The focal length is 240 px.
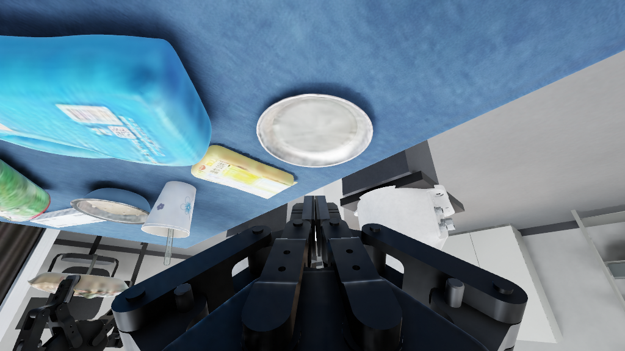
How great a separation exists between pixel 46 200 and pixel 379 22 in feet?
2.073

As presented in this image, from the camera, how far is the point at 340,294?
0.071m

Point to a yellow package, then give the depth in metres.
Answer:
(263, 179), 0.373 metres

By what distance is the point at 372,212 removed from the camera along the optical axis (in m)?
0.428

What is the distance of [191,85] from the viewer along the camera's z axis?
0.724ft

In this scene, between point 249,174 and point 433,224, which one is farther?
point 433,224

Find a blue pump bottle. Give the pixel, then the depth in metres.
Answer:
(73, 80), 0.165 metres

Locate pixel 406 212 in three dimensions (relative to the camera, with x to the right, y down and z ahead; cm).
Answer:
(15.7, 6.1, 39.8)

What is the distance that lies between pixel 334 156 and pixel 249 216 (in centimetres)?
34.4

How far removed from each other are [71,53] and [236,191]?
31.9 cm

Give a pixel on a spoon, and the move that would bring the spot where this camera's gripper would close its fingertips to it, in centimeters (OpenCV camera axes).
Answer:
(170, 242), offset (-25.7, 9.6, 27.7)

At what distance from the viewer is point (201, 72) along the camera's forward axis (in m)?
0.227

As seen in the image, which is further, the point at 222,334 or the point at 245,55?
the point at 245,55

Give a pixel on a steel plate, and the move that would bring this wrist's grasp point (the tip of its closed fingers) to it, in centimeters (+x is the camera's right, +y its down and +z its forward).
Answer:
(282,124), offset (-3.7, -8.6, 13.5)

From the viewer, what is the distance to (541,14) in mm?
178

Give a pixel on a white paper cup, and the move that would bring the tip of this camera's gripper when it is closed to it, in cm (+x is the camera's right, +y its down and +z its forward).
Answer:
(168, 212), offset (-23.9, 3.7, 24.1)

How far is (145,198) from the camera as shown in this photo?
50.5 cm

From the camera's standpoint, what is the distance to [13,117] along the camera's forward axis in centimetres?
19.5

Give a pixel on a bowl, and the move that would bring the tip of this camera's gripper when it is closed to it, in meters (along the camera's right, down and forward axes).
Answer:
(102, 198), offset (-0.375, 0.016, 0.272)

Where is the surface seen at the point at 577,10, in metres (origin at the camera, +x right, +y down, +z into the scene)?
(0.194, -0.121, 0.176)

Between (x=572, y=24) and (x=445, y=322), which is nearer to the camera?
(x=445, y=322)

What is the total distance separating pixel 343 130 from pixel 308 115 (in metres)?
0.050

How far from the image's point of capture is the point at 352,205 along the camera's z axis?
48.5 centimetres
